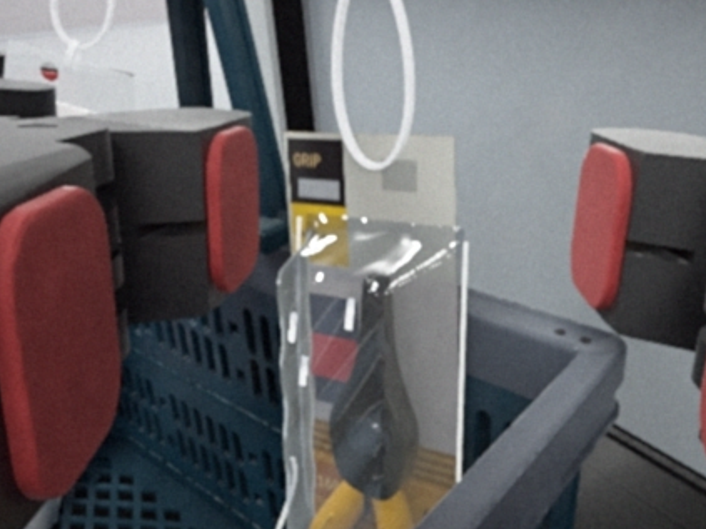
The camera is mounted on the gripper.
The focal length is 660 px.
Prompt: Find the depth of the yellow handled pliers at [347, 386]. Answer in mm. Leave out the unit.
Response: 161

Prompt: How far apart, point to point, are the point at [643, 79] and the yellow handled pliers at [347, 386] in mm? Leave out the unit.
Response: 199

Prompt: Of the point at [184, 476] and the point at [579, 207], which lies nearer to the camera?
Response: point at [579, 207]

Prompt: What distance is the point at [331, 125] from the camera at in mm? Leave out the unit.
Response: 493

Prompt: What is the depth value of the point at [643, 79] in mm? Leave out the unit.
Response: 273

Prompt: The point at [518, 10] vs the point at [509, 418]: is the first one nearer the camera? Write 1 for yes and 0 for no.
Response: 0

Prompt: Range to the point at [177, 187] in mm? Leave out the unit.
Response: 130

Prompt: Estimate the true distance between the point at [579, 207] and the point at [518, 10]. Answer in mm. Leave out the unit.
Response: 199

